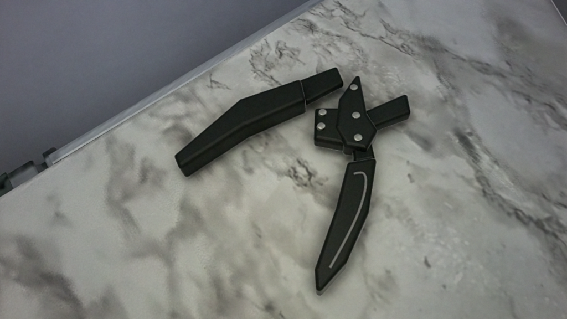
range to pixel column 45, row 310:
221 millimeters
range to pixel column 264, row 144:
267 millimeters
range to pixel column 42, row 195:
262 millimeters
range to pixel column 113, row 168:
269 millimeters
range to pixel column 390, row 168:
249 millimeters
